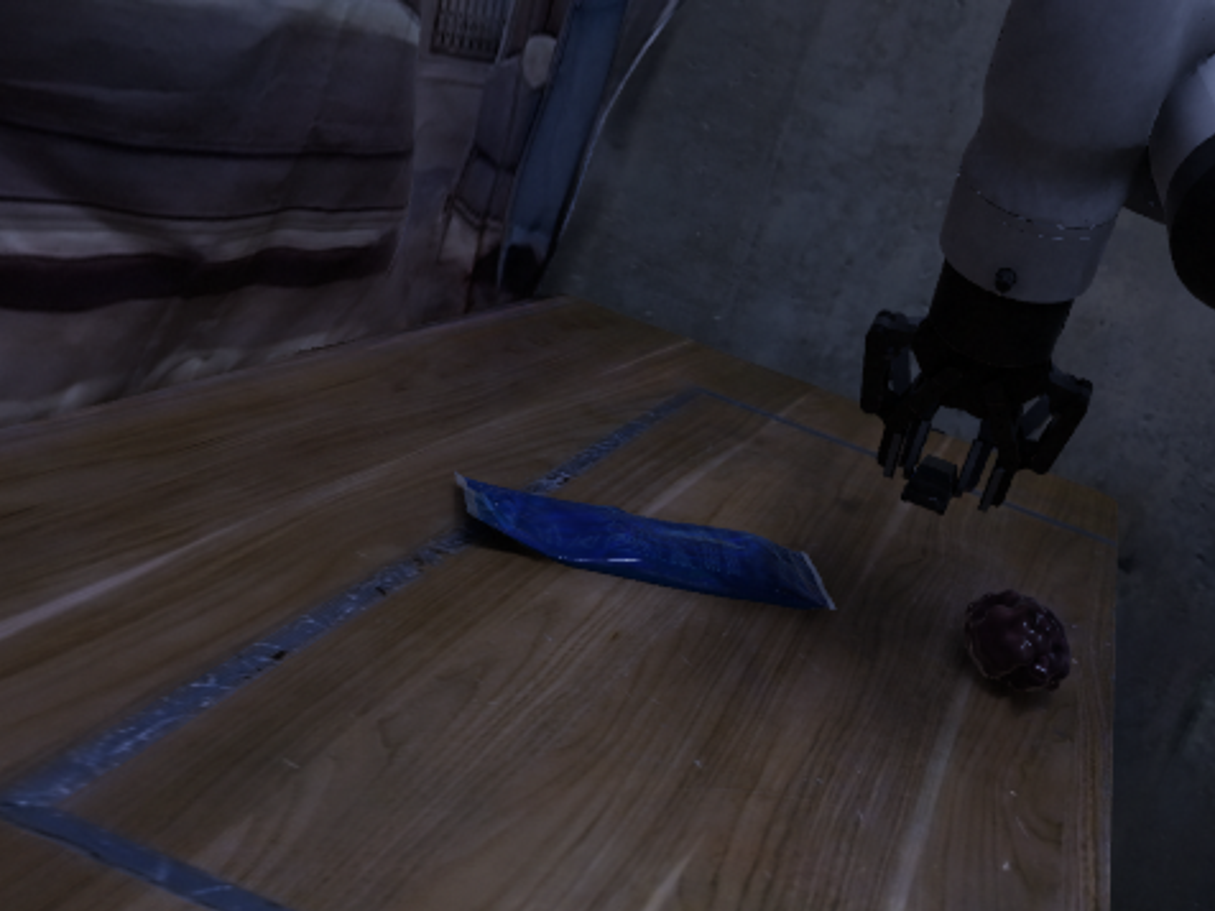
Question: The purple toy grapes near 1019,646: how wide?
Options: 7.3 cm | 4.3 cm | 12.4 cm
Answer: 7.3 cm

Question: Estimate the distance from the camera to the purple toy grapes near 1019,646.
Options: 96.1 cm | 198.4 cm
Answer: 96.1 cm

